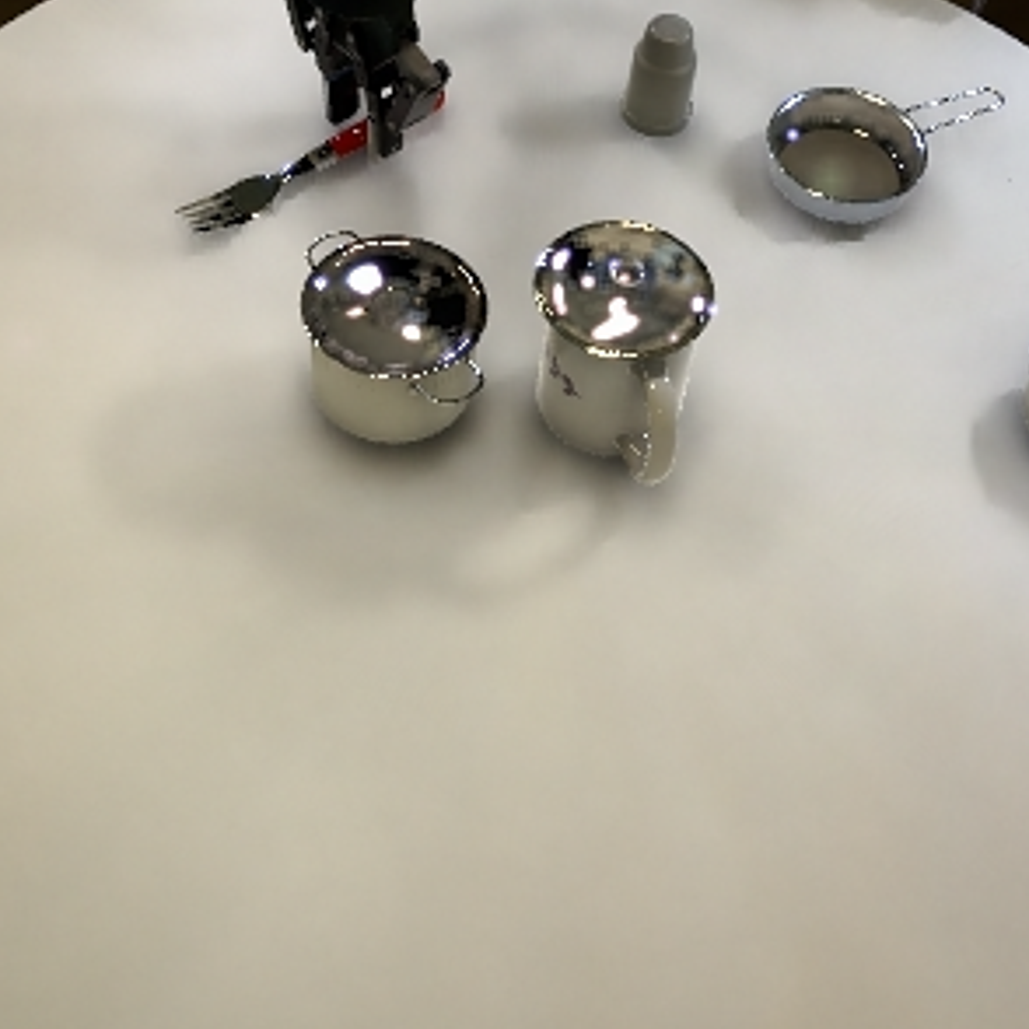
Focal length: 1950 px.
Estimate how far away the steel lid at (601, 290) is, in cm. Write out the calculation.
Actual span ~ 9.4 cm
Edge pixels: (535, 290), (714, 290)
Span in the image = 714 - 535 = 179 px
Depth = focal length * actual span / span in the image = 1950 * 9.4 / 179 = 102.4 cm
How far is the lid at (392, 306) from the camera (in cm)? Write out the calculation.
Actual span ~ 9.7 cm
Edge pixels: (301, 306), (485, 306)
Span in the image = 485 - 301 = 184 px
Depth = focal length * actual span / span in the image = 1950 * 9.7 / 184 = 102.8 cm
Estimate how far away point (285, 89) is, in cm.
122.2
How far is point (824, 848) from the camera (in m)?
0.950
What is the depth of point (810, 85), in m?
1.265
